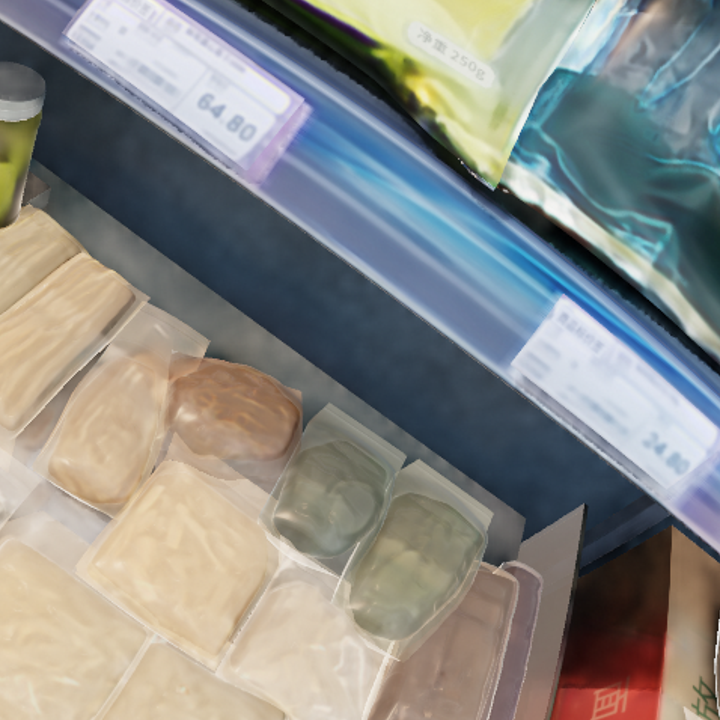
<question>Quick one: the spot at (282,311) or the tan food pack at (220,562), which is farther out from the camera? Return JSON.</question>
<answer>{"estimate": "spot at (282,311)"}</answer>
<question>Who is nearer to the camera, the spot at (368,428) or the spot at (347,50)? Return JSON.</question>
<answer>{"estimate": "spot at (347,50)"}</answer>
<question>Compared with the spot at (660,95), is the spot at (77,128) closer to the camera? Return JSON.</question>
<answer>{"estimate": false}</answer>
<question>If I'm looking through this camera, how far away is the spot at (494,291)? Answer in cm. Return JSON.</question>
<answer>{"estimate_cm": 24.2}</answer>
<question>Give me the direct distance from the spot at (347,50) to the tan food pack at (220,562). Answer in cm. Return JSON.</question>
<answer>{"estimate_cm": 33.1}</answer>
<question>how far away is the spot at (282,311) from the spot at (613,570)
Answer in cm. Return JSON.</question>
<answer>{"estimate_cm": 40.4}</answer>
